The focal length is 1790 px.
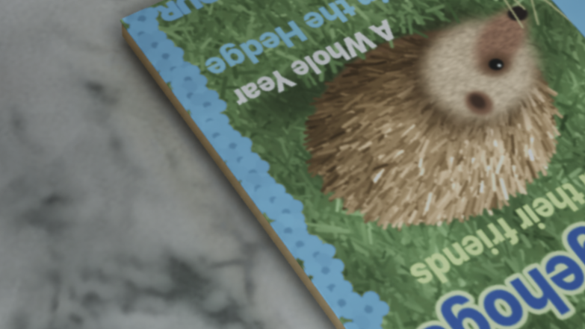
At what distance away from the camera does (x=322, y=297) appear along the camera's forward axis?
1.634ft

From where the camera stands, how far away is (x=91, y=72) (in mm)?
544

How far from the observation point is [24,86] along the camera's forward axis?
0.540m

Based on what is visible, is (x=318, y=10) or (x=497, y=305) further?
(x=318, y=10)

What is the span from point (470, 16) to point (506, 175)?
0.059 m

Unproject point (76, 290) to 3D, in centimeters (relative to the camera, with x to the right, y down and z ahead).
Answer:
(-6.0, 3.5, 50.3)

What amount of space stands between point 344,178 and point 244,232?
3.3 cm

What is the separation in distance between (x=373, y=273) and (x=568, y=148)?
0.074 metres

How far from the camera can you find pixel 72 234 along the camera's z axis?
1.681 ft

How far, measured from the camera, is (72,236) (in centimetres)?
51.2

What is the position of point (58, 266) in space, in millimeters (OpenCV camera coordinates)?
(-66, 29, 506)

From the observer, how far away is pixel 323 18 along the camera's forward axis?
0.550 metres

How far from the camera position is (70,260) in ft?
1.666

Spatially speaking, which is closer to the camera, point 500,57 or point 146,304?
point 146,304

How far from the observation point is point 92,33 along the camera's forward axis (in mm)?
553

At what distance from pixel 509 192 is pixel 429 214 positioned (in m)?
0.025

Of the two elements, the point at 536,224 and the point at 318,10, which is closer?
the point at 536,224

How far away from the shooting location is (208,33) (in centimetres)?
54.4

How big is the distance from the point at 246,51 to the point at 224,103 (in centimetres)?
2.0

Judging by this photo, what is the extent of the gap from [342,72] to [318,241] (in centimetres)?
6.0

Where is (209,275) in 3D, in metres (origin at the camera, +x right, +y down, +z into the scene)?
(-0.023, 0.032, 0.507)
